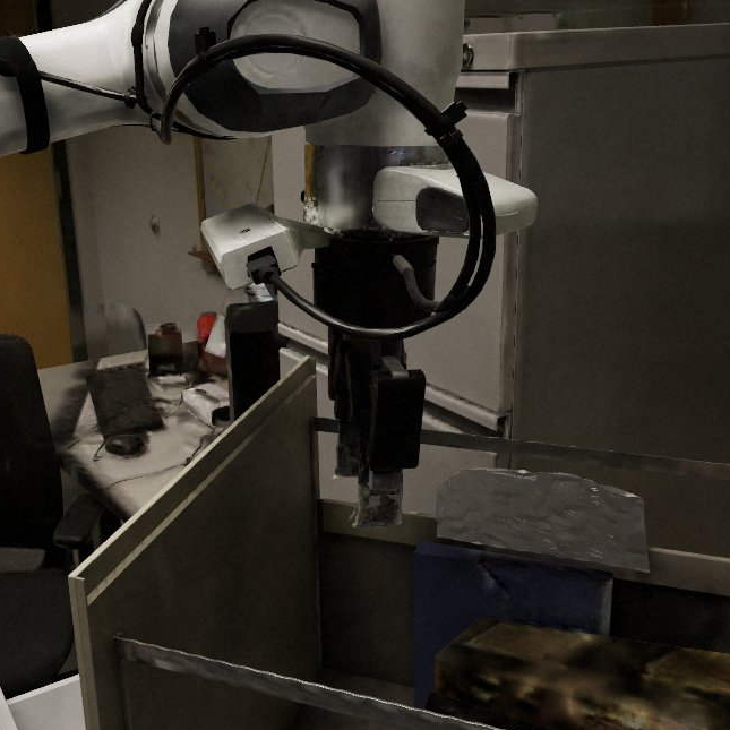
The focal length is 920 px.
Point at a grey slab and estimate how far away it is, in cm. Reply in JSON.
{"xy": [556, 520], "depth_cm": 69.8}
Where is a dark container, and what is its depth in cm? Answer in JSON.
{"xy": [165, 361], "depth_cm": 248.3}
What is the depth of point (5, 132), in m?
0.52
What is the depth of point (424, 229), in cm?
49.0
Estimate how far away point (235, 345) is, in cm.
162.9
